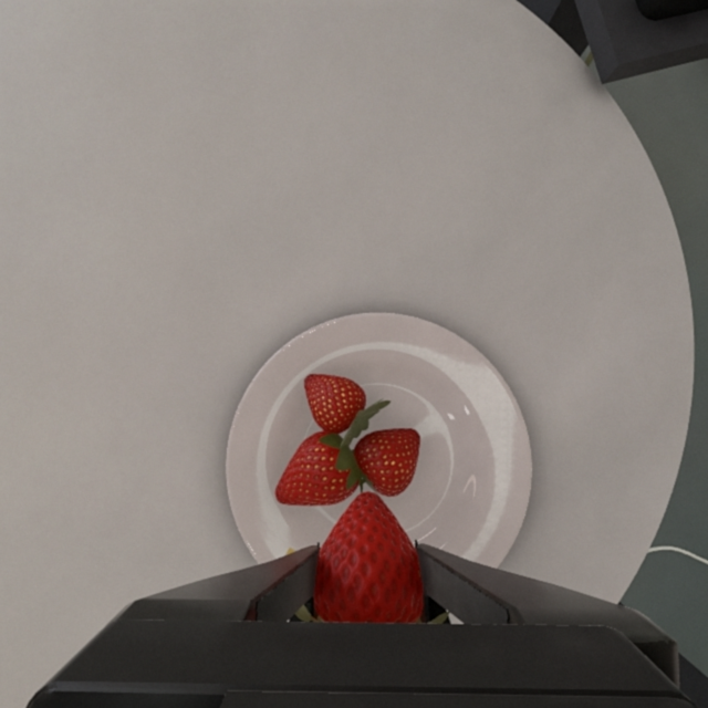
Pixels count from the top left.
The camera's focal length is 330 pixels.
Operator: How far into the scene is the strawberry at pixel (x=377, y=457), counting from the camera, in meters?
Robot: 0.152 m
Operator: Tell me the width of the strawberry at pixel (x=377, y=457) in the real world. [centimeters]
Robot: 2.8 cm
